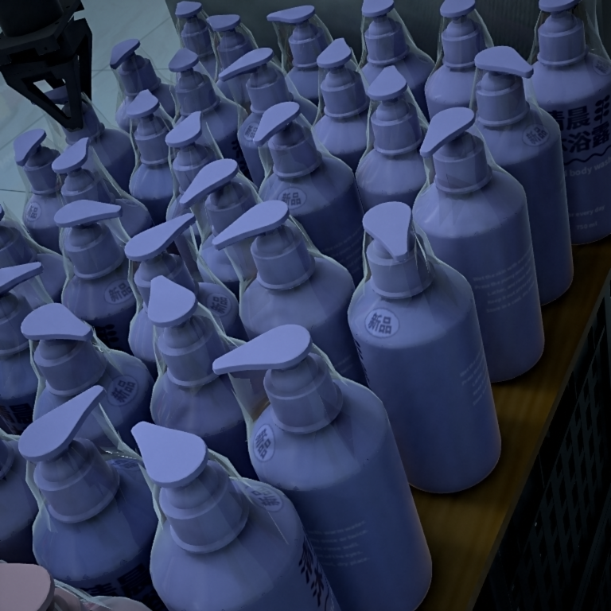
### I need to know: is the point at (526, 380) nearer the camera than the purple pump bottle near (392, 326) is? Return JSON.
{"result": false}

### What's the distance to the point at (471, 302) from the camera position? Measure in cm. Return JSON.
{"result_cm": 52.7}

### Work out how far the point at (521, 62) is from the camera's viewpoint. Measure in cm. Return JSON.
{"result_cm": 60.4}

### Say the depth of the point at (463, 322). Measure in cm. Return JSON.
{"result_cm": 51.8}

